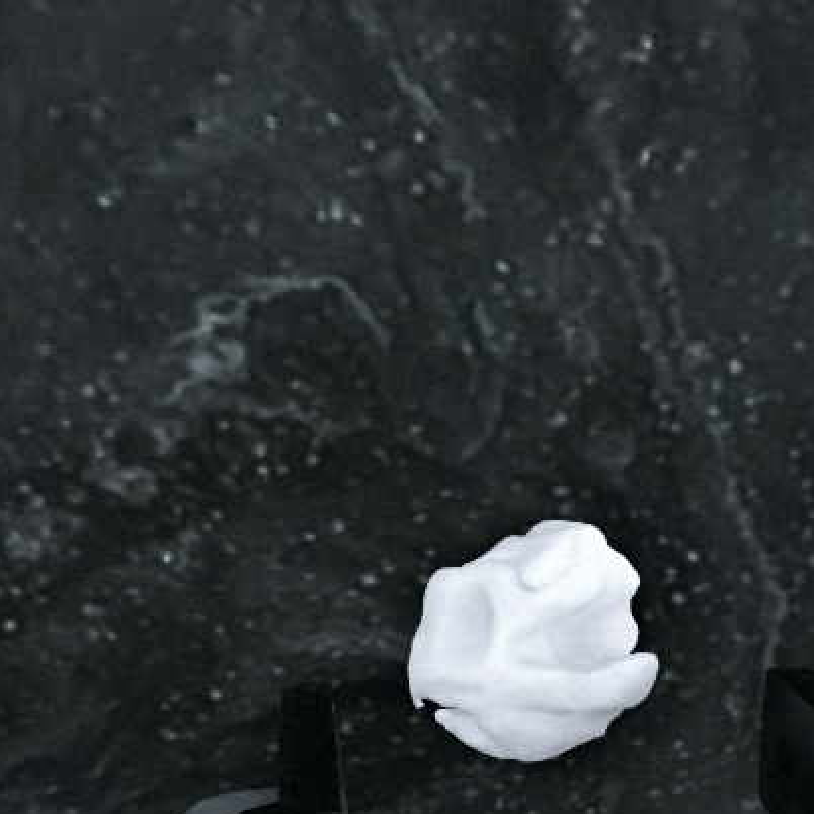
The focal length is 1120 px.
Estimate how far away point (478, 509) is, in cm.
17.9
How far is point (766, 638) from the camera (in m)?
0.188
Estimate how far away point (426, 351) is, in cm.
17.0
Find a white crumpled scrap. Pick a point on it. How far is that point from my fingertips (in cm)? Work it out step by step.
Where the fingertips would meet: at (539, 718), depth ~ 16.8 cm
White crumpled scrap: at (527, 614), depth ~ 16.7 cm
Ahead = object depth - fingertip depth = 16.7 - 16.8 = -0.1 cm
Right of the fingertips ~ -0.2 cm
Down from the fingertips ~ -1.6 cm
Straight-line distance = sqrt(ahead**2 + right**2 + down**2) = sqrt((-0.1)**2 + (-0.2)**2 + (-1.6)**2) = 1.6 cm
